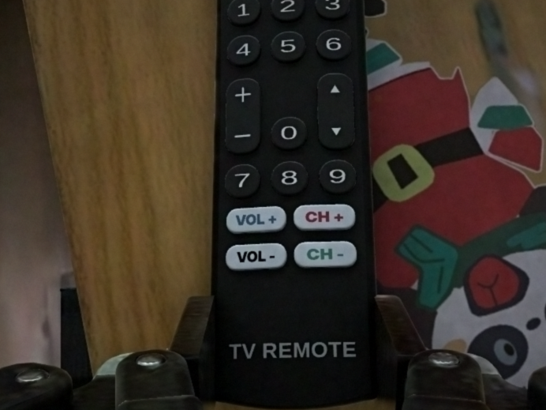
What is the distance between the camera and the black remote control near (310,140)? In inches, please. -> 6.9 inches
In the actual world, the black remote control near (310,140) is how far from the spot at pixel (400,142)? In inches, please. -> 1.8 inches
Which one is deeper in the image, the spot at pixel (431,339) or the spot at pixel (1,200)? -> the spot at pixel (1,200)
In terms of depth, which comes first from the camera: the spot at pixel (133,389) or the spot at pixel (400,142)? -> the spot at pixel (133,389)
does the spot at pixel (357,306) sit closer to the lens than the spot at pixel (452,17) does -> yes
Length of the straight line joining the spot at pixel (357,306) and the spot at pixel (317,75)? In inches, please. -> 2.2 inches
